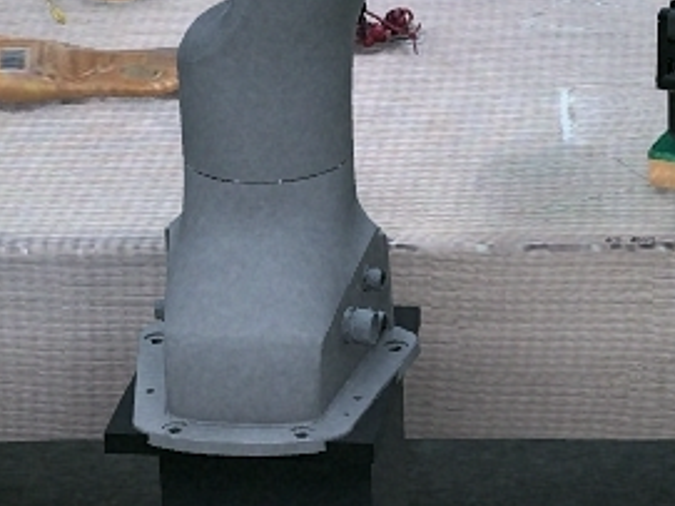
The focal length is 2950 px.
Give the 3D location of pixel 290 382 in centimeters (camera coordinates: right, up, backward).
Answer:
(-2.9, -8.0, -182.3)

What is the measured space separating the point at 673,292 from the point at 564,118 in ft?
0.849

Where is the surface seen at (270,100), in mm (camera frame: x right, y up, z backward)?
(-42, 94, -1829)

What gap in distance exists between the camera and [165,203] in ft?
7.264

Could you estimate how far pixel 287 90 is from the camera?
5.997ft

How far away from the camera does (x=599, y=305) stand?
2.141m

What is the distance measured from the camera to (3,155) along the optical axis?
2.317 m

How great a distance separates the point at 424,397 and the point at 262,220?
1.235ft

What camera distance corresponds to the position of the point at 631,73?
2.431 meters

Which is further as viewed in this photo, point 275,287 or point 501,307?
point 501,307

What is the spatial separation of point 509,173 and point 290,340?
46.3cm

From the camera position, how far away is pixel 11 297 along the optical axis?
217.7 cm

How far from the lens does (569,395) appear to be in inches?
85.82

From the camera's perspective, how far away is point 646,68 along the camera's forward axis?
244.0 centimetres

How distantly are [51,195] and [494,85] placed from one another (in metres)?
0.400

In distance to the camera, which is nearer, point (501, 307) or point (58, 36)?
point (501, 307)

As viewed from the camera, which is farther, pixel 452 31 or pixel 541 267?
pixel 452 31
